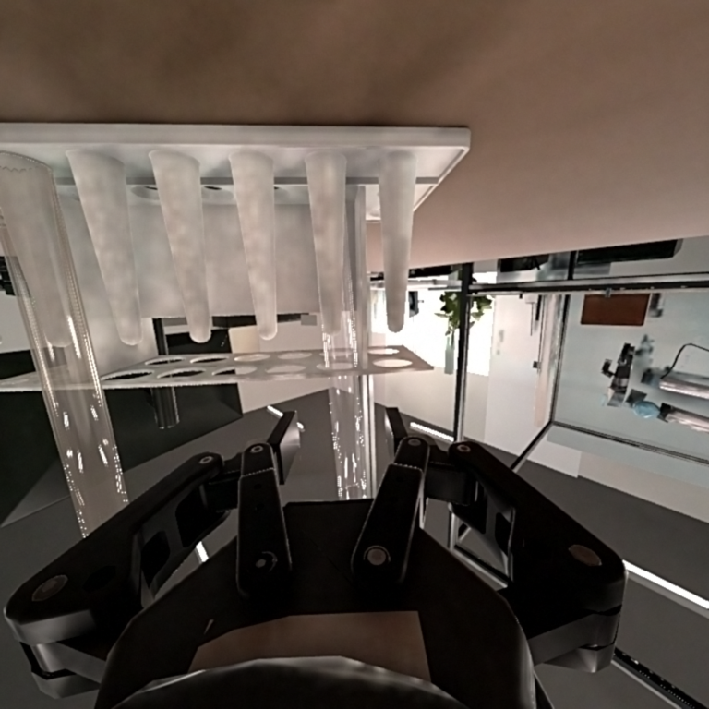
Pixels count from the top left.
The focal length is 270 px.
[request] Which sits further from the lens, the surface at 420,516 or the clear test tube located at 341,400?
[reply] The clear test tube located at 341,400.
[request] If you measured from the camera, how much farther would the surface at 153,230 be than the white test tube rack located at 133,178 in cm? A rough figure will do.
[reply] 4 cm.
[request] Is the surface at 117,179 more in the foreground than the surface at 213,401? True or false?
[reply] True.
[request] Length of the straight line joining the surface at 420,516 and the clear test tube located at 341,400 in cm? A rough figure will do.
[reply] 7 cm.
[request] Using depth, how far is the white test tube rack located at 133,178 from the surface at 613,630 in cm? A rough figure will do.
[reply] 21 cm.
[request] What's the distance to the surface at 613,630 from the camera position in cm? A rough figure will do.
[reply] 6 cm.
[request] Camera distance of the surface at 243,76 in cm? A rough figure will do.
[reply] 7 cm.
